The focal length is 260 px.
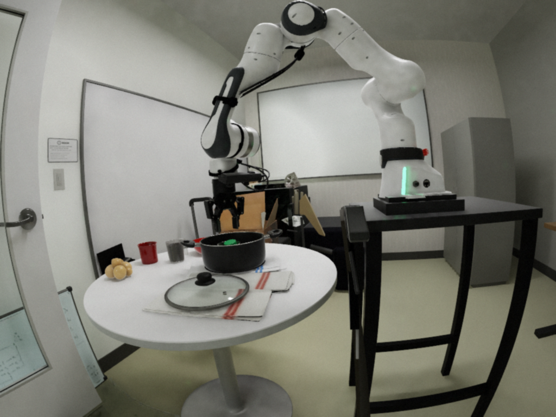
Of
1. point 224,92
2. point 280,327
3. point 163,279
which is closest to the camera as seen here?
point 280,327

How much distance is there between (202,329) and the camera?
51.7cm

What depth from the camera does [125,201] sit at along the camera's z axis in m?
1.501

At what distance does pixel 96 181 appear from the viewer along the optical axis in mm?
1286

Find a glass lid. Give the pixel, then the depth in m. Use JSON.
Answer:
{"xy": [213, 295], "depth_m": 0.645}

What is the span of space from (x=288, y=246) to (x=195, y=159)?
1451 millimetres

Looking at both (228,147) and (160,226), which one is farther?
(160,226)

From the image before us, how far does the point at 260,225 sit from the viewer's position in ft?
4.991

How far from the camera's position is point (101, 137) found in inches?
51.46

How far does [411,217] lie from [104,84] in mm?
1754

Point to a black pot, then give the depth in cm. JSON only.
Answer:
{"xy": [238, 254], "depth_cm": 85.2}

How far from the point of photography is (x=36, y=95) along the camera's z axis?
72.1 cm

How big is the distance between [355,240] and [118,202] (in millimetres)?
1497

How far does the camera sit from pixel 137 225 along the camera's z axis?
5.231ft

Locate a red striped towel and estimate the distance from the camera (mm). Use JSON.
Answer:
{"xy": [253, 300], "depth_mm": 649}

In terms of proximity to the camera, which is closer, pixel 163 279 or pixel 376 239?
pixel 376 239

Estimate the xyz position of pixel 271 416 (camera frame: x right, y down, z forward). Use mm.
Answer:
(-30, 933, 931)

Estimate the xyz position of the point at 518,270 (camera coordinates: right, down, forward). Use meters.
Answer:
(0.728, 0.188, 0.549)

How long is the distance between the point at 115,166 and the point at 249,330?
141.8cm

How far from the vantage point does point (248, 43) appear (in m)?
0.638

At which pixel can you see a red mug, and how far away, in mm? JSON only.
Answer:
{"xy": [149, 247], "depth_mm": 1025}

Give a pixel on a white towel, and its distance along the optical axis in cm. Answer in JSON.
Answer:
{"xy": [271, 258], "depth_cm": 101.2}

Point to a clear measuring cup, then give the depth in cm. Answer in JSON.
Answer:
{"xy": [176, 251], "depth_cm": 103.7}
